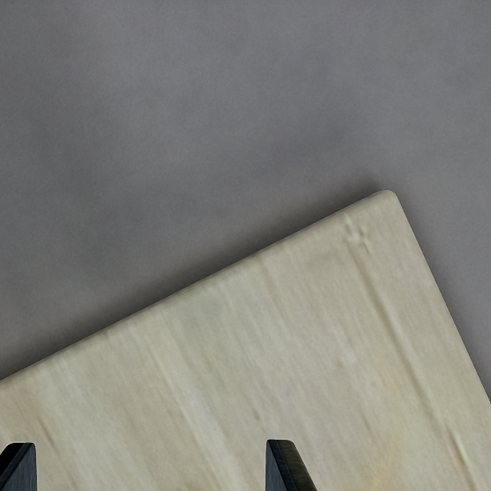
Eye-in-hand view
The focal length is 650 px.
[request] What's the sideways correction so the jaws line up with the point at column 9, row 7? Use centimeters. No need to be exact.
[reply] left by 6 cm
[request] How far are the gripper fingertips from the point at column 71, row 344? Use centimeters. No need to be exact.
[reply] about 10 cm
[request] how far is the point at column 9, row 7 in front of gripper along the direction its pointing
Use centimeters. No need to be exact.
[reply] about 10 cm
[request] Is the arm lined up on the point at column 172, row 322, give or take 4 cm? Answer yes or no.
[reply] yes
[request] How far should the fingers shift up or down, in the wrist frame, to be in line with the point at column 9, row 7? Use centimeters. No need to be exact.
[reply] up by 14 cm
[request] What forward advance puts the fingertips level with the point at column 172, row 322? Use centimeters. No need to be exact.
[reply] about 8 cm
